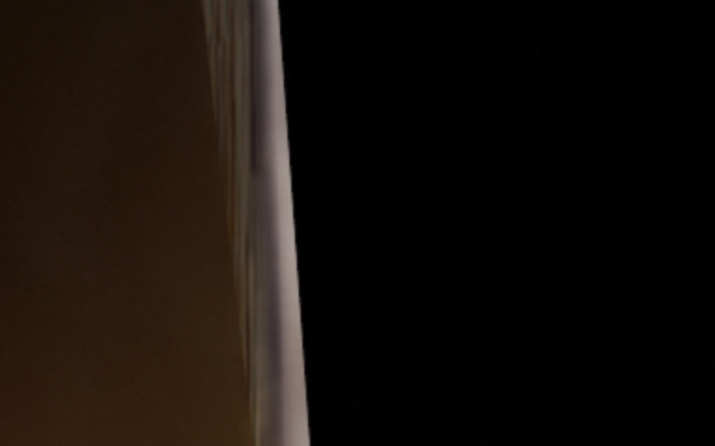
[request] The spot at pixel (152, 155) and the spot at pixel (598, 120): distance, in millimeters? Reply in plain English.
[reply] 219 mm or so.
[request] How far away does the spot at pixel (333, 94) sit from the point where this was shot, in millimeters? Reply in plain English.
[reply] 1098 mm, roughly.
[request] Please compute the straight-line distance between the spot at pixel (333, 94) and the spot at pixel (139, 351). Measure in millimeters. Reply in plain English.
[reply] It comes to 214 mm.
